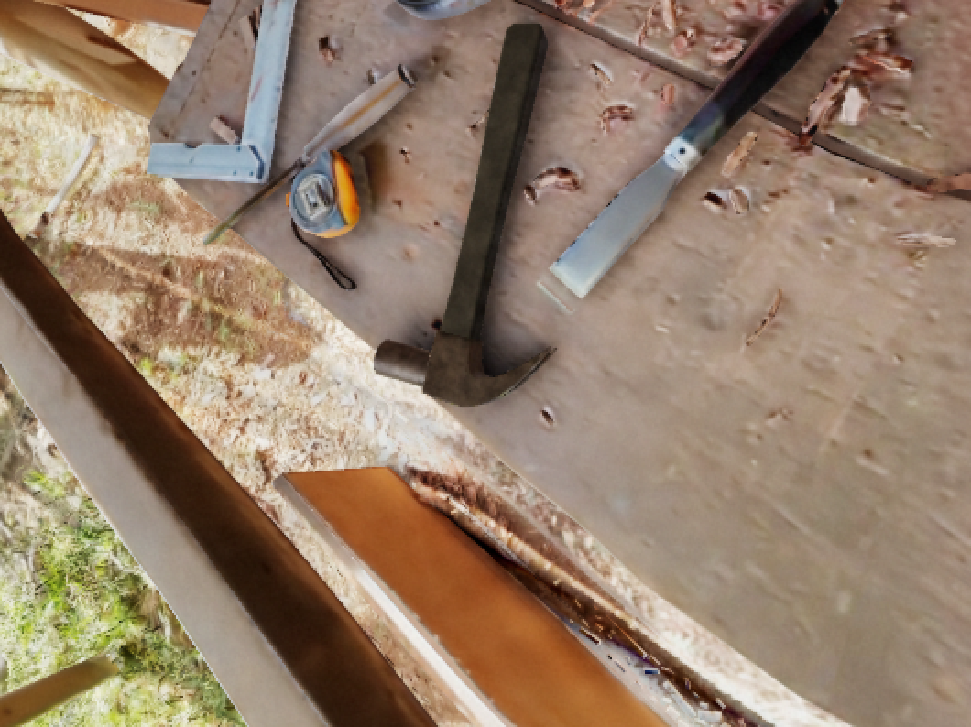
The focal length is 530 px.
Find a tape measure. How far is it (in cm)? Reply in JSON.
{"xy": [327, 184], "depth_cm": 42.7}
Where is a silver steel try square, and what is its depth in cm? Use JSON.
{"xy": [239, 165], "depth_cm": 49.1}
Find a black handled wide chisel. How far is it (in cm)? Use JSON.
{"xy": [777, 41], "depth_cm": 32.5}
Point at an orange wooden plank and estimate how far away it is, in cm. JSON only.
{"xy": [392, 553], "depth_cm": 91.6}
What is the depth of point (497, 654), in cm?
81.7
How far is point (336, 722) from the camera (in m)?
0.314
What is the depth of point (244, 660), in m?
0.335
